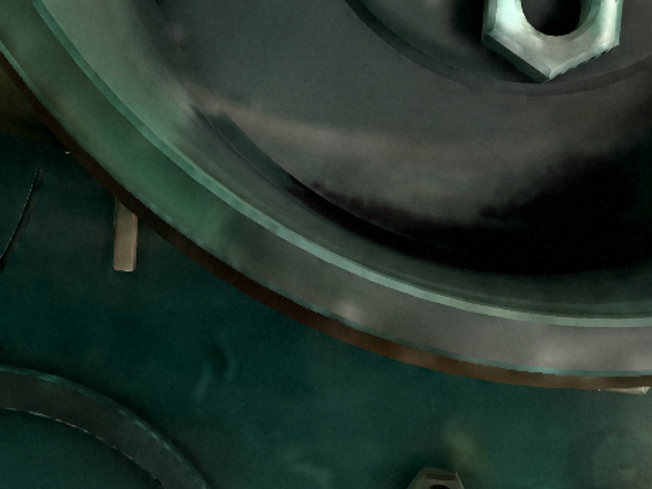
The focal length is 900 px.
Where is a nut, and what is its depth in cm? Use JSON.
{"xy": [546, 54], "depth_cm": 8.2}
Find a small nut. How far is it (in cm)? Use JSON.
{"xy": [424, 478], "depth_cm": 13.5}
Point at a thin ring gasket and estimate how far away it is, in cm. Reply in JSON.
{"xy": [58, 404], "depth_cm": 13.4}
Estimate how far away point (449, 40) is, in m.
0.09
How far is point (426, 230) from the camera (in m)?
0.09
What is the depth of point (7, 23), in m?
0.06
